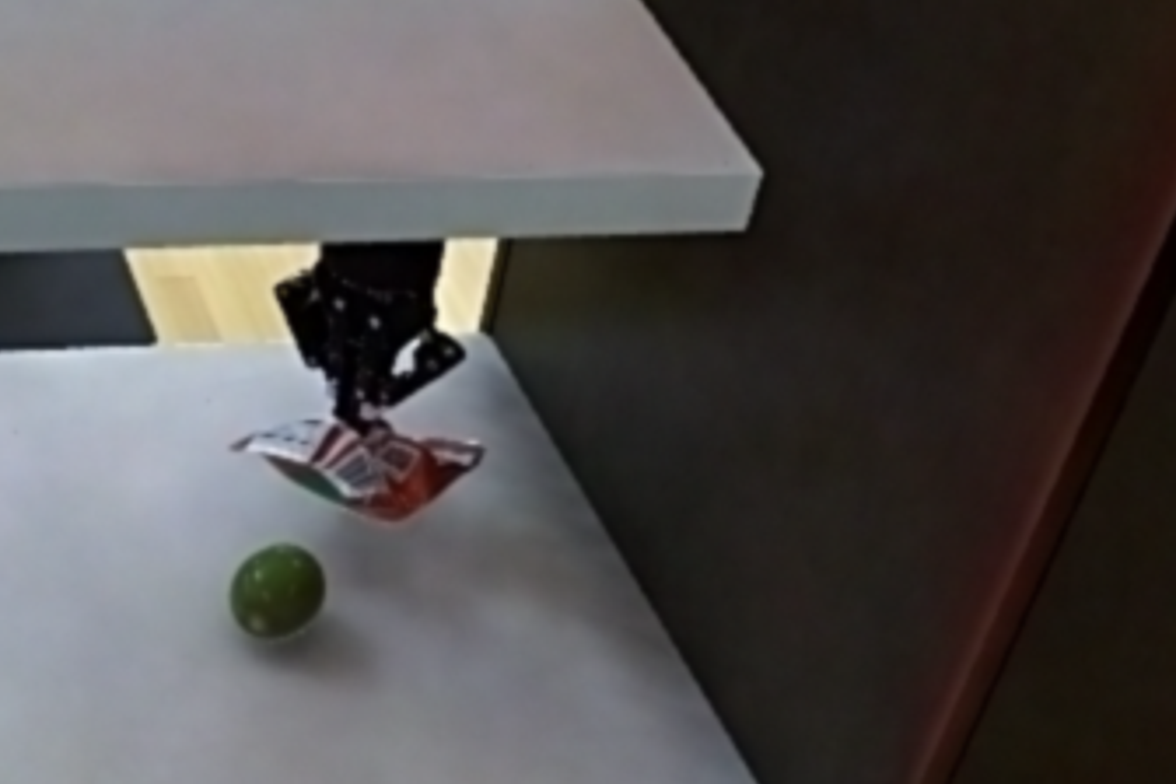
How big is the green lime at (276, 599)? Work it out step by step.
True span ≈ 6.0 cm
Edges: (276, 542), (276, 639)
Apparent span = 639 - 542 = 97 px
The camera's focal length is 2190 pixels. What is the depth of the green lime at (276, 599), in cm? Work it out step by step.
Depth = focal length × true span / apparent span = 2190 × 6.0 / 97 = 135.5 cm
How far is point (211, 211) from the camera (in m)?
0.778
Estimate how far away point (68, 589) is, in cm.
136.2
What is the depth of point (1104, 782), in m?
1.228
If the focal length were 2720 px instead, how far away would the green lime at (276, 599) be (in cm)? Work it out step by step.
Depth = focal length × true span / apparent span = 2720 × 6.0 / 97 = 168.2 cm
